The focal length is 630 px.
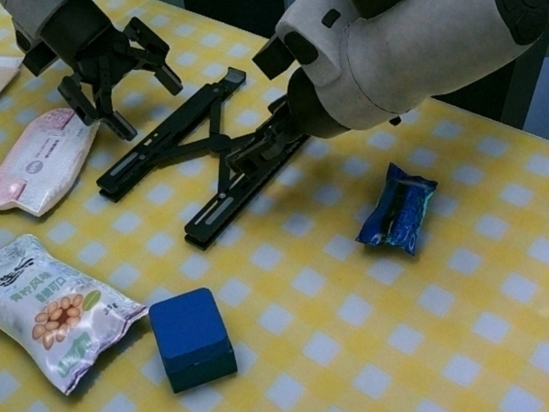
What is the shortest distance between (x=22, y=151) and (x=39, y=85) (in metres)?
0.181

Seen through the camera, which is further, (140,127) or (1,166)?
(140,127)

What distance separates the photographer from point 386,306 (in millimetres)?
622

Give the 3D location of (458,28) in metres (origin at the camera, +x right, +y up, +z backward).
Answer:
(0.121, 0.118, -0.444)

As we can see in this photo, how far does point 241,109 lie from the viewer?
837 millimetres

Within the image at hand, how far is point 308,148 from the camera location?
2.554 ft

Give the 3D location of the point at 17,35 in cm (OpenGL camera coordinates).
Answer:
(-31.5, 21.0, -75.5)

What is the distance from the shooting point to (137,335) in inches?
24.11

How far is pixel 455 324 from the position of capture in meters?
0.606

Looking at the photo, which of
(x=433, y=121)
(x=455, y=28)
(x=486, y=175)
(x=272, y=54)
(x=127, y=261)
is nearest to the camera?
(x=455, y=28)

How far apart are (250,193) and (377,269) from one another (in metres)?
0.162

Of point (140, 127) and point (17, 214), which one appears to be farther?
point (140, 127)

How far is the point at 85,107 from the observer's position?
711mm

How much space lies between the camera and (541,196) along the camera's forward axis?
705 mm

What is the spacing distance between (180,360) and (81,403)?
0.377 feet

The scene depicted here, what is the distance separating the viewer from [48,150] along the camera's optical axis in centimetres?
76.6

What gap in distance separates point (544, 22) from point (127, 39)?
479 mm
